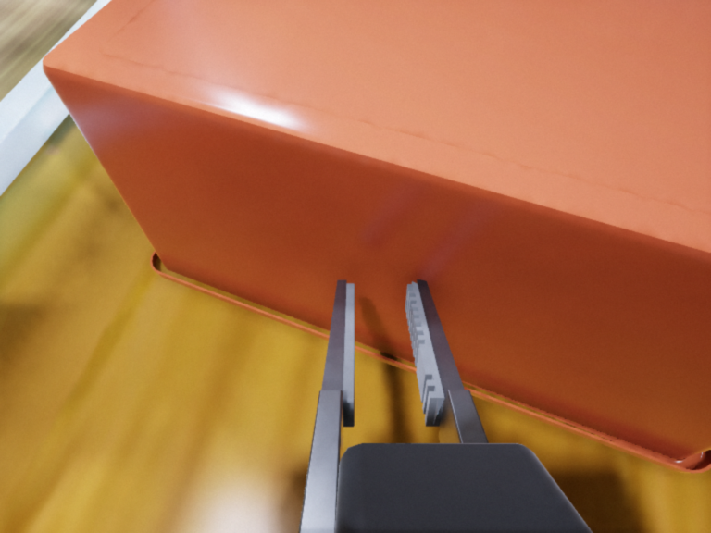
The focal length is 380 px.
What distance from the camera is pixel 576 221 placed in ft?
0.33

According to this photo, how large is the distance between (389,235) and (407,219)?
1.2 centimetres

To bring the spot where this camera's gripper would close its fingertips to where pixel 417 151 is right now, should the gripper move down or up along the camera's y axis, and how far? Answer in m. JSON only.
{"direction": "up", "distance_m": 0.044}

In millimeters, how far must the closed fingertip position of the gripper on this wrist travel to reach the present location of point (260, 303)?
105

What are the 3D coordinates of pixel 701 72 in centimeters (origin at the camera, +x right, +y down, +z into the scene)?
(11.2, -6.3, 12.4)

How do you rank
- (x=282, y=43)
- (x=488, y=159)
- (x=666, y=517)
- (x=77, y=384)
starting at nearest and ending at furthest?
(x=488, y=159), (x=282, y=43), (x=666, y=517), (x=77, y=384)

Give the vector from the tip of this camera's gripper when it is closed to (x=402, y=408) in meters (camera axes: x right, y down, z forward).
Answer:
(0.015, 0.065, 0.055)

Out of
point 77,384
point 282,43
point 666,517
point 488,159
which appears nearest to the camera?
point 488,159

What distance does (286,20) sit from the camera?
0.14 meters

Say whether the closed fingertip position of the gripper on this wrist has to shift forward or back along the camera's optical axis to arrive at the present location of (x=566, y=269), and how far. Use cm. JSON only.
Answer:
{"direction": "back", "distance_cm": 3.5}

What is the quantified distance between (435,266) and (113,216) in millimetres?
233

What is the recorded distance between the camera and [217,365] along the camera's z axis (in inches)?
8.46

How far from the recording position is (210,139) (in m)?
0.13

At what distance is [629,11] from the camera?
14.0 cm

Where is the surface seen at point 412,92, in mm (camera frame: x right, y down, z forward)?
(18, -55, 121)

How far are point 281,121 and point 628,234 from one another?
0.10 metres

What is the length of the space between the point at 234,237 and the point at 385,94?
94 mm

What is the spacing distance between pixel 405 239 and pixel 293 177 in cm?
4.3

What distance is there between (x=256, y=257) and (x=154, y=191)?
0.172ft

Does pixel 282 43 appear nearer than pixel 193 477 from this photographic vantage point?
Yes

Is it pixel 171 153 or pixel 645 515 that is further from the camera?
pixel 645 515

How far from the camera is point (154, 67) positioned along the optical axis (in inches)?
5.03

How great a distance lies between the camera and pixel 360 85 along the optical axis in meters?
0.12

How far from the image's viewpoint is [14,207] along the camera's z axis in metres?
0.27

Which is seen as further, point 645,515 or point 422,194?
point 645,515

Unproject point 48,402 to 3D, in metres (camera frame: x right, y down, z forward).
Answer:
(-0.165, 0.073, 0.206)

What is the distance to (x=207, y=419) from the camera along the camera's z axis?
202mm
